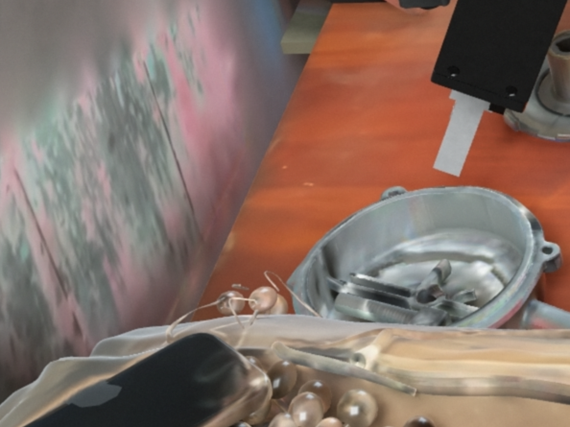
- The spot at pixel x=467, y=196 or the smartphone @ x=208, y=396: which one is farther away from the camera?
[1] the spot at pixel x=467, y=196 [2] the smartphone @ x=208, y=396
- 1
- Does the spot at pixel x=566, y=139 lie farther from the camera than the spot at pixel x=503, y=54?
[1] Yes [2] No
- 1
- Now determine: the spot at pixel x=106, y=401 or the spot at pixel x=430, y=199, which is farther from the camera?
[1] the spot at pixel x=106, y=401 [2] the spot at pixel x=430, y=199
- 2
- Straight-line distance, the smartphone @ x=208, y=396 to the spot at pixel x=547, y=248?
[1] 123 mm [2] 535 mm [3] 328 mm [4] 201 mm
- 3
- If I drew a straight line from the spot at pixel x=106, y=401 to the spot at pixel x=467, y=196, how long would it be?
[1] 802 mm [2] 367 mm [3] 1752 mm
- 2
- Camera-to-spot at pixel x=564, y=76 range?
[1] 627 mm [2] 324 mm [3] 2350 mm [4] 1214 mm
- 4
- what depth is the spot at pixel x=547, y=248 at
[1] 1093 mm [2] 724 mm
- 1
